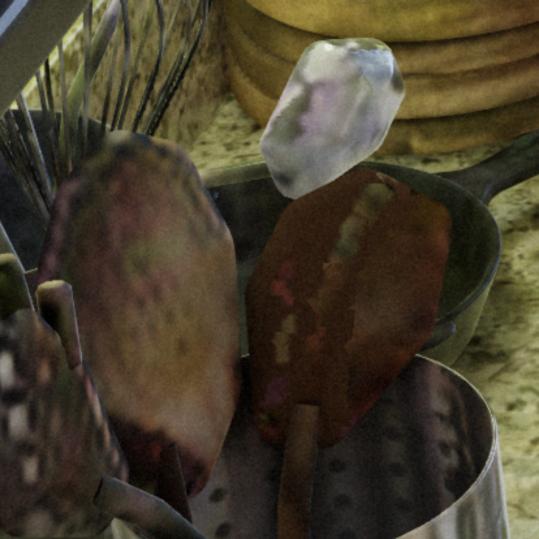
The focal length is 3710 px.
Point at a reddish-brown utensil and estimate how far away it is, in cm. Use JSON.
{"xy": [384, 254], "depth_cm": 110.4}
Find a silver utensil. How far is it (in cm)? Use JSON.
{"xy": [344, 81], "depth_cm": 116.4}
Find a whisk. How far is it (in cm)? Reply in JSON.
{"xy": [171, 87], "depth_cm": 122.1}
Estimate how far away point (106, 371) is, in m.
1.070
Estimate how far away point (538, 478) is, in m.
1.360
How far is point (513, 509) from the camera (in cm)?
134.7
